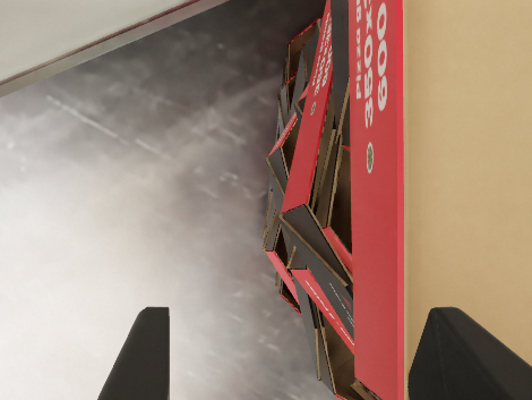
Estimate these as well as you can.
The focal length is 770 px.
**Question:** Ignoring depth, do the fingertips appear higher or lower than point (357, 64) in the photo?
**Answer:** Lower.

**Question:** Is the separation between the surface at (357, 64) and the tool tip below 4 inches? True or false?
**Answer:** True.

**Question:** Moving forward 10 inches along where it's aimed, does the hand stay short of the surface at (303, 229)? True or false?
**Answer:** False.

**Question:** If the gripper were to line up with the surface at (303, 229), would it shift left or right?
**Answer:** Right.

